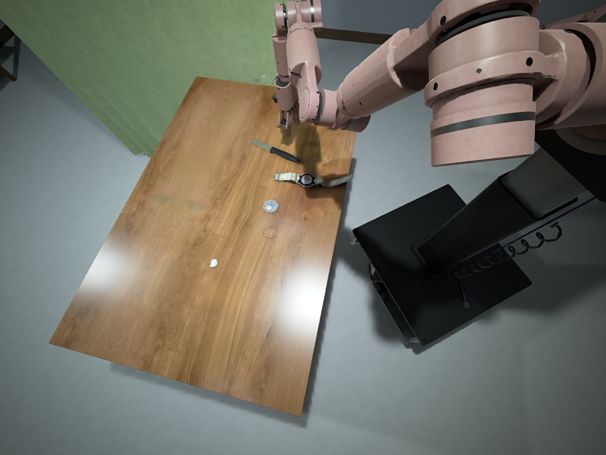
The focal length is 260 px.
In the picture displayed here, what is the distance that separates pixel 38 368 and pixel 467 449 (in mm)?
2132

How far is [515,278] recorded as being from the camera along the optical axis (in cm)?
113.3

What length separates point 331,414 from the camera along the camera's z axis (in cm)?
123.1

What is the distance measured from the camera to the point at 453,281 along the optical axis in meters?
1.139

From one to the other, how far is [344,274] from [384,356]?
1.497 feet

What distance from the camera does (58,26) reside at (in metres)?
1.035

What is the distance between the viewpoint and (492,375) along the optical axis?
4.156 ft

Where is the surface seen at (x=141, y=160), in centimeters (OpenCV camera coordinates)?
(-115.1, -47.9, 186.2)

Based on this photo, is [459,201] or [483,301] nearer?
[483,301]

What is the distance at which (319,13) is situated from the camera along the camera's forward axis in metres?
0.562

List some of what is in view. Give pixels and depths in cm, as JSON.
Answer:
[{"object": "white strap watch", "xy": [304, 182], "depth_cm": 85.0}]

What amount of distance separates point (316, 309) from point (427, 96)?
0.580 metres

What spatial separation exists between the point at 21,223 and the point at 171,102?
1.390m

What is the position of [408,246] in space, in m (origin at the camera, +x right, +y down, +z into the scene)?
(0.489, 0.089, 1.208)

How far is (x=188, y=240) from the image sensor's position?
80.3 centimetres

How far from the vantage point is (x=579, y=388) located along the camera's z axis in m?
1.231

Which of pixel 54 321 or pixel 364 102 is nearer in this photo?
pixel 364 102

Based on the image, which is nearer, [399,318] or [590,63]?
[590,63]
